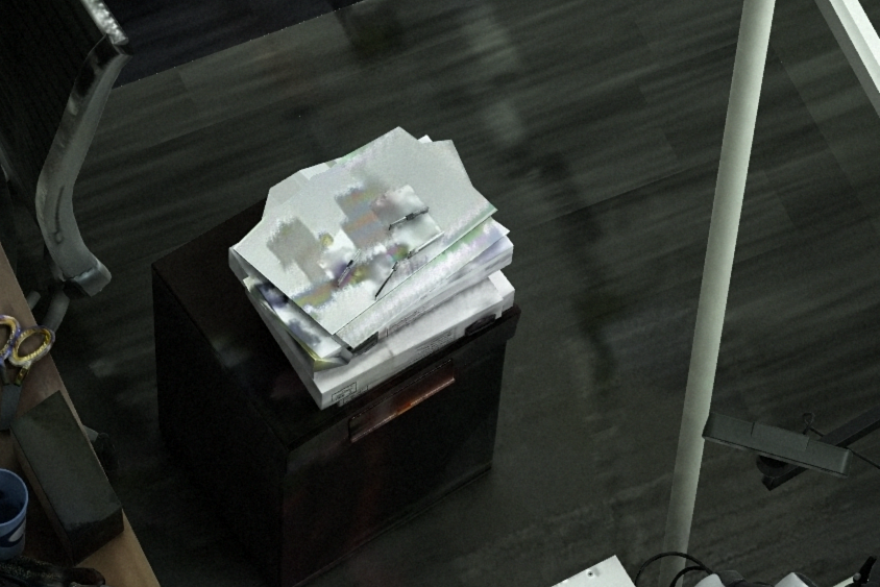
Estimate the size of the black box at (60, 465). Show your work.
True size ≈ 19.3 cm
Edge pixels: (30, 409), (103, 546)
Size in pixels = √((103 − 30)² + (546 − 409)²) = 155 px
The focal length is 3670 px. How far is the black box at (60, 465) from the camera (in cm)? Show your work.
Depth = focal length × true size / size in pixels = 3670 × 19.3 / 155 = 457.0 cm
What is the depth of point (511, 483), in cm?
547.3
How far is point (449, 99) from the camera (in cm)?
578.5
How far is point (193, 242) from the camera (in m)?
5.056
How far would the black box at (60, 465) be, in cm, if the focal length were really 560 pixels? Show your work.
Depth = focal length × true size / size in pixels = 560 × 19.3 / 155 = 69.7 cm
